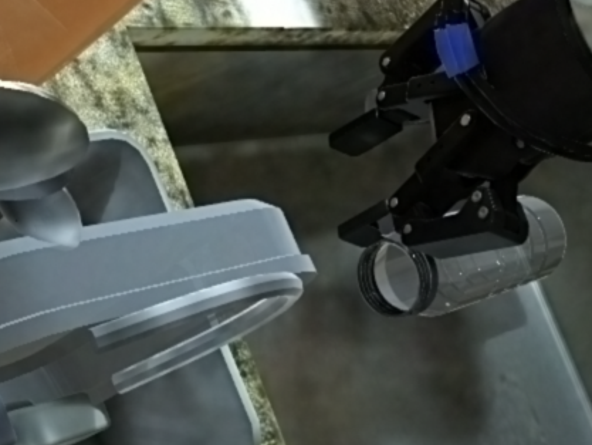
Say the depth of the point at (469, 245).
A. 61 cm
B. 23 cm
C. 38 cm
A. 61 cm
Tell me if the point at (534, 105) is nearer to the camera than 100 cm.
A. No
B. Yes
B. Yes
How much greater is the camera distance to the point at (212, 186) than to the point at (181, 40)?
A. 36 cm
B. 11 cm
C. 20 cm
C. 20 cm
